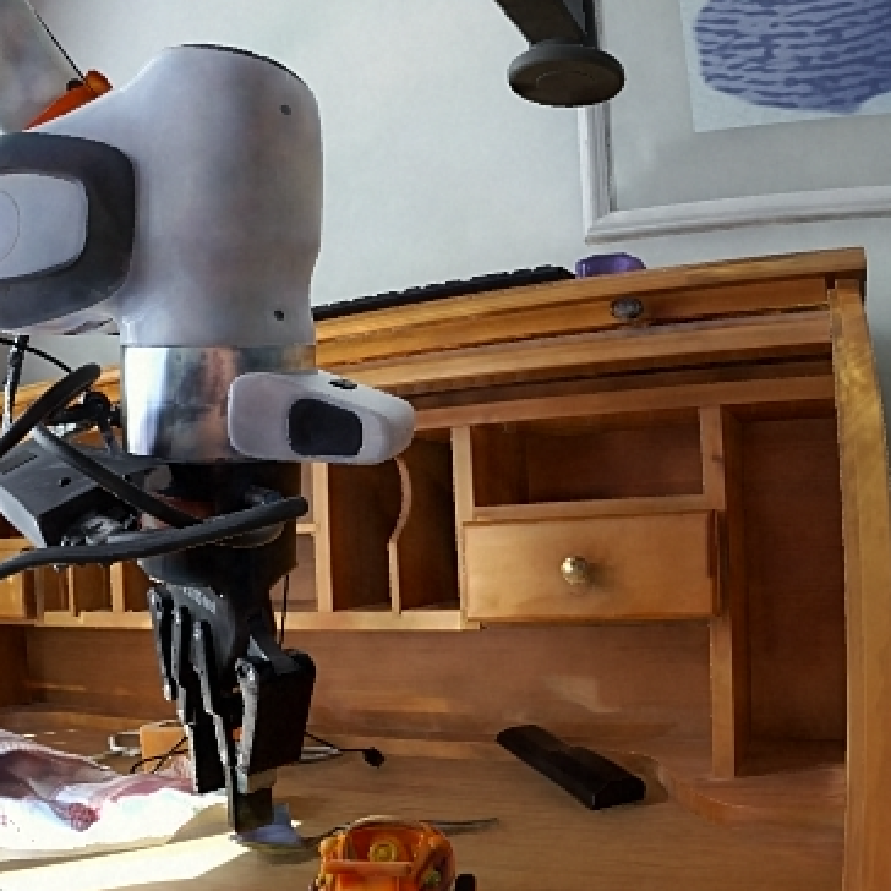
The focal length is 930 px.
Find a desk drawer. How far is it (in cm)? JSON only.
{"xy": [644, 547], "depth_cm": 71.9}
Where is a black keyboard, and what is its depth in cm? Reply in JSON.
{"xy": [429, 294], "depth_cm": 75.8}
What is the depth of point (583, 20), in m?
0.259
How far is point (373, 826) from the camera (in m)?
0.494
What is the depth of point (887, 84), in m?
0.845
